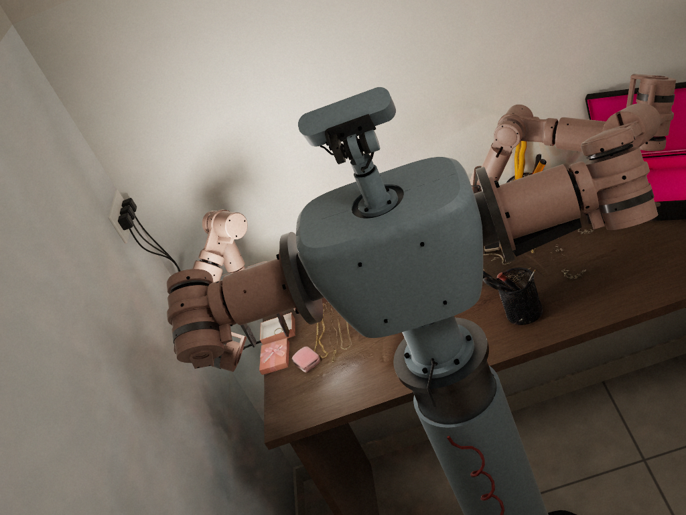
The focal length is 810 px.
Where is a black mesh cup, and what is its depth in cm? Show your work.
Location: (528, 308)
Edges: (511, 268), (527, 324)
Apparent span = sqrt((527 - 511)^2 + (324 - 268)^2) = 58 px
True span: about 12.7 cm
Depth = focal length * true span / apparent span = 810 * 12.7 / 58 = 177.4 cm
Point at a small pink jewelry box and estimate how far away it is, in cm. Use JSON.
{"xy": [304, 359], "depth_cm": 193.1}
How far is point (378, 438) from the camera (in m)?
2.592
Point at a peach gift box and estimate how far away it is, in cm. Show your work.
Location: (271, 357)
Edges: (260, 360), (288, 352)
Apparent span = sqrt((288 - 260)^2 + (360 - 352)^2) = 29 px
True span: about 7.3 cm
Depth = focal length * true span / apparent span = 810 * 7.3 / 29 = 203.9 cm
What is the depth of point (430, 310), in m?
1.367
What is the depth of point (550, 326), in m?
1.757
